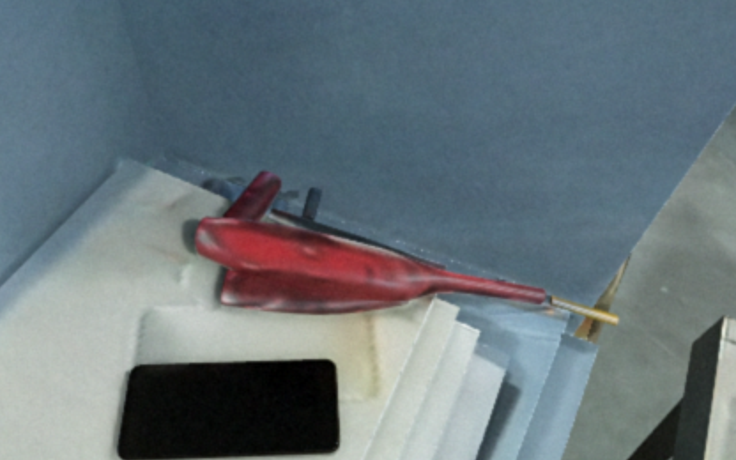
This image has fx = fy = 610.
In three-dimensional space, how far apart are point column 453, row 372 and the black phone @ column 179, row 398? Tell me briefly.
Roughly 20.7 centimetres in a straight line.
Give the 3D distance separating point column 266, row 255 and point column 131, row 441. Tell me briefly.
It's about 15.7 centimetres.
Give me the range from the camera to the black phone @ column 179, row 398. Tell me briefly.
40.4 centimetres.
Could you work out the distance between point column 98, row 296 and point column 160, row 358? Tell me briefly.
Roughly 7.7 centimetres in a straight line.
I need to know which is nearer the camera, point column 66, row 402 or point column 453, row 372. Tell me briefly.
Point column 66, row 402 is in front.
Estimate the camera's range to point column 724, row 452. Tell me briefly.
Approximately 46.7 centimetres.
